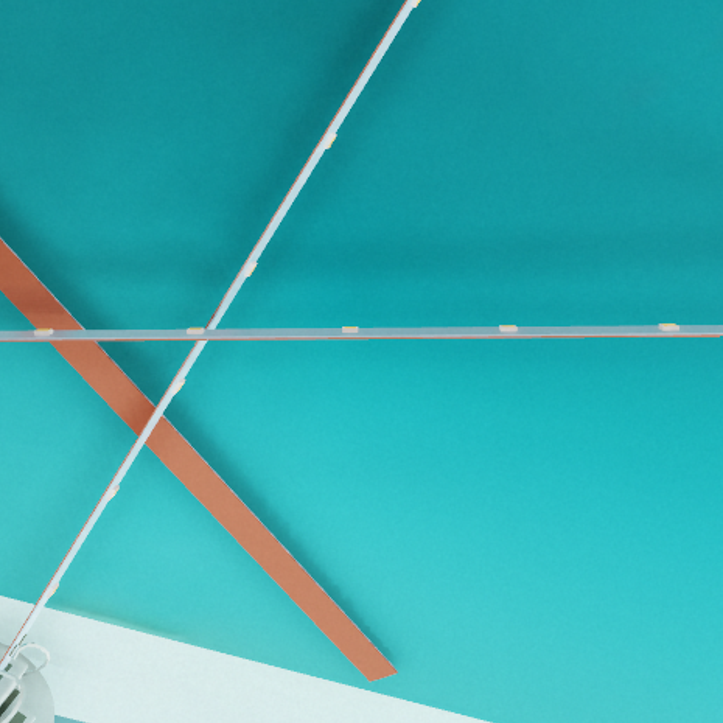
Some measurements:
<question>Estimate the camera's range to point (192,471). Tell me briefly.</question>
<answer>Somewhere near 9.3 inches.</answer>
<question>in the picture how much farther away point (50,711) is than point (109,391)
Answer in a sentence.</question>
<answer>My estimate is 1.5 inches.</answer>
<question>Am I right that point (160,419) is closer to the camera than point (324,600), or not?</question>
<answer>Yes.</answer>
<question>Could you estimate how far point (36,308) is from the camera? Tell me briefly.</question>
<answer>8.3 inches from the camera.</answer>
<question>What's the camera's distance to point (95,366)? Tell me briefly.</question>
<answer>Looks like 8.6 inches.</answer>
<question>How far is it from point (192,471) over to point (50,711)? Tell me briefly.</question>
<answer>Roughly 3.4 inches in a straight line.</answer>
